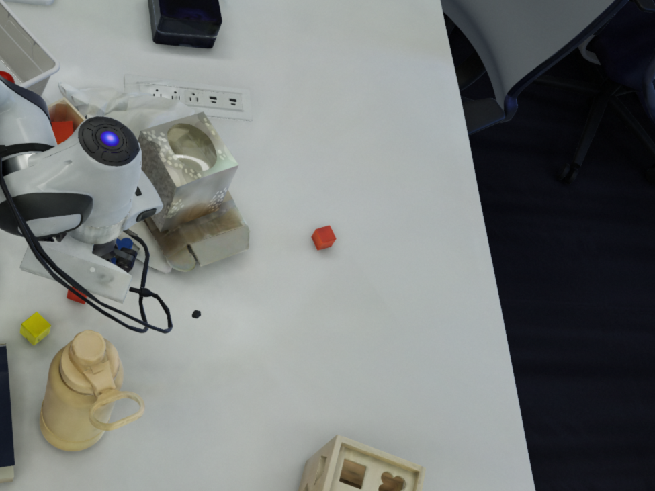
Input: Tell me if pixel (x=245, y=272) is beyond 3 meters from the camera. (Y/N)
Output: N
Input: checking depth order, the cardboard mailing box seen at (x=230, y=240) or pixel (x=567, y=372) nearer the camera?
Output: The cardboard mailing box seen at (x=230, y=240) is in front.
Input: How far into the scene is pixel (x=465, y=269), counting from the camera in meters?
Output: Maybe 1.57 meters.
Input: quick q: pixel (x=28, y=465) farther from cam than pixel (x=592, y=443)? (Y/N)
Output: N
